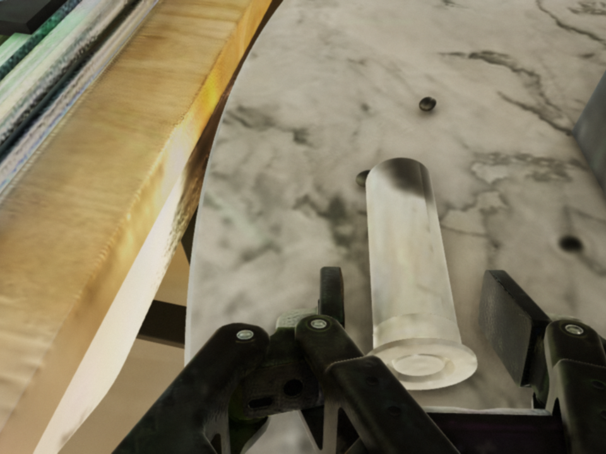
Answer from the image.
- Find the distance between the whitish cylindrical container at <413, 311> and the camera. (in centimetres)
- About 14.4 centimetres from the camera.
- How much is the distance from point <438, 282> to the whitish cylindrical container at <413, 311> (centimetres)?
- I'd say 1.6 centimetres.
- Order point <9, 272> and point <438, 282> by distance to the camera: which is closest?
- Point <438, 282>.
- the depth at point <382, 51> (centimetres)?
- 28.1 centimetres.
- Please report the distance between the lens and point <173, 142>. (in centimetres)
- That's 28.7 centimetres.
